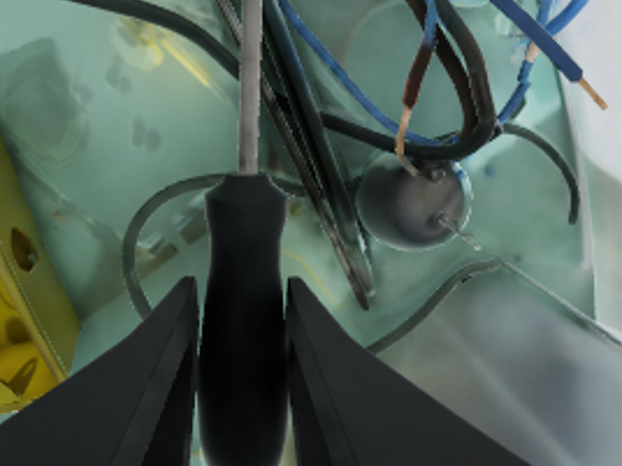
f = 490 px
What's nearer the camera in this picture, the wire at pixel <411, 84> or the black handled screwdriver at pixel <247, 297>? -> The black handled screwdriver.
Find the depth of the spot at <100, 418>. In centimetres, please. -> 5.4cm.
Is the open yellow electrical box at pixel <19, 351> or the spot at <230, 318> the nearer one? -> The spot at <230, 318>.
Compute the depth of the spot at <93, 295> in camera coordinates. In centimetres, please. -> 19.3cm.
